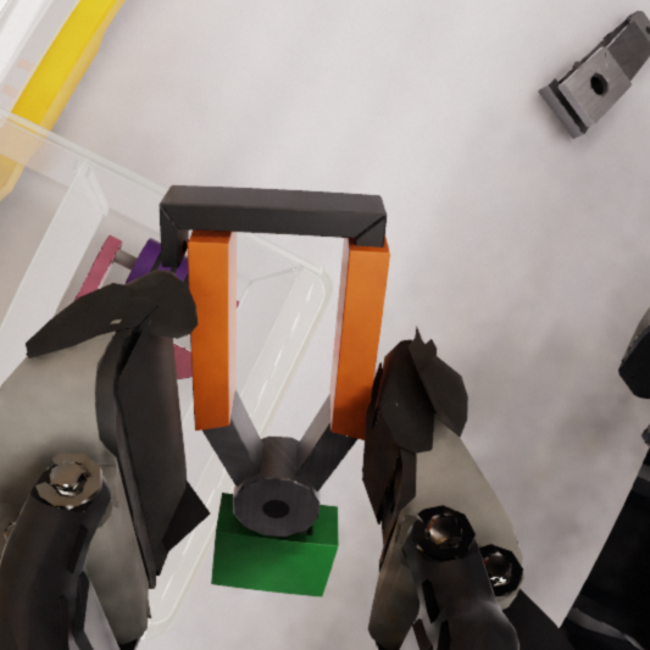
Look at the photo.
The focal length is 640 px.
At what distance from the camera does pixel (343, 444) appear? roughly 12.9 cm
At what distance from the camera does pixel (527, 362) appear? roughly 30.8 cm
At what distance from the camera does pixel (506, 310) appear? roughly 30.4 cm
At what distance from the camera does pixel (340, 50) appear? roughly 28.0 cm
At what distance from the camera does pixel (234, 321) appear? roughly 12.3 cm
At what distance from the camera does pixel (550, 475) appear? roughly 31.3 cm
